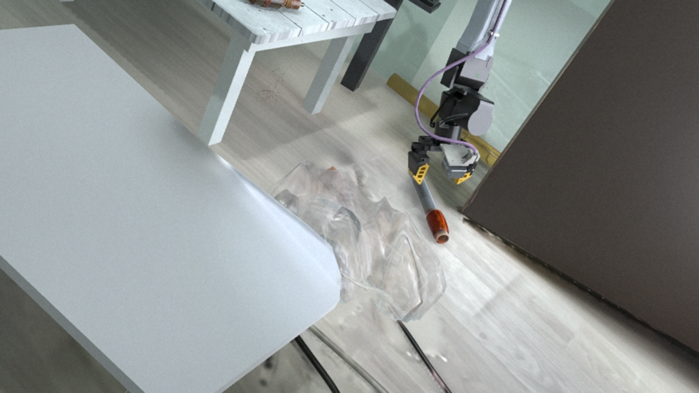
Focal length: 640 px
What is the depth separation between pixel (319, 260) and pixel (564, 167), the farther of the two? Use cm.
About 55 cm
Estimate the camera's range to the grey pipe seen at (439, 226). Use cm.
About 137 cm
How far is pixel (93, 355) from where the picture was taken? Use cm.
About 60 cm
